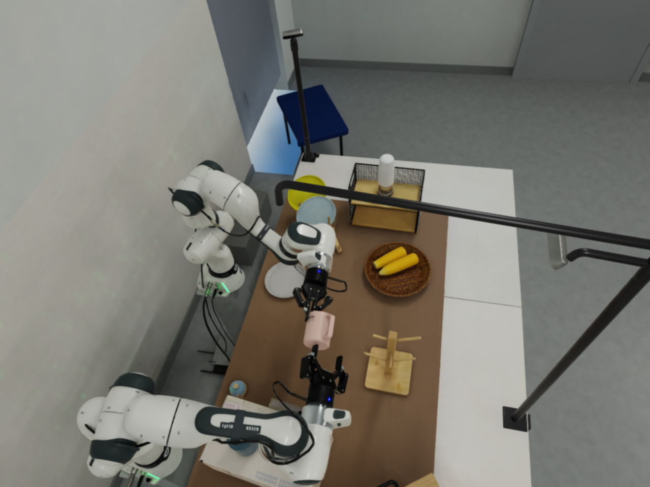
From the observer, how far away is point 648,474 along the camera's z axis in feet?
6.693

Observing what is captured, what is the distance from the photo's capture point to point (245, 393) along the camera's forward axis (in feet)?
5.434

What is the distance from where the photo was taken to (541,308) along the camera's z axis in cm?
258.9

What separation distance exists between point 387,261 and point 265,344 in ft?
2.029

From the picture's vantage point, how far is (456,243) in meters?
1.993

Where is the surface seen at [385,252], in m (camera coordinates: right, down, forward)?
(0.271, 0.042, 1.976)

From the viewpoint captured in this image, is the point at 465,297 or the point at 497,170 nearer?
the point at 465,297

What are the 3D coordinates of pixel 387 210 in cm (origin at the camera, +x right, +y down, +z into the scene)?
(30.1, -15.7, 212.4)

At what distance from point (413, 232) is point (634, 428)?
57.71 inches

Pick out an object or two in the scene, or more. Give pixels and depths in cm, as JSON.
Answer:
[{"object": "wooden mug stand", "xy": [392, 364], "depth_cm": 155.9}, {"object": "pink mug", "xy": [319, 326], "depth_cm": 130.8}]

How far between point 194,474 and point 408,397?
2.581 feet

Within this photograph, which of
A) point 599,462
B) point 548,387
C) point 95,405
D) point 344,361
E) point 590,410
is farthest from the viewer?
point 590,410

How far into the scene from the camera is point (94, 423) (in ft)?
3.641

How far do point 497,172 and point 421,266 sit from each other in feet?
2.386

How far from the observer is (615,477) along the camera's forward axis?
2.042 meters

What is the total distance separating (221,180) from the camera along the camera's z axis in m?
1.428

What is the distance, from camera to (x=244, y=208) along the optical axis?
1.435m

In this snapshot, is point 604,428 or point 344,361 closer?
point 344,361
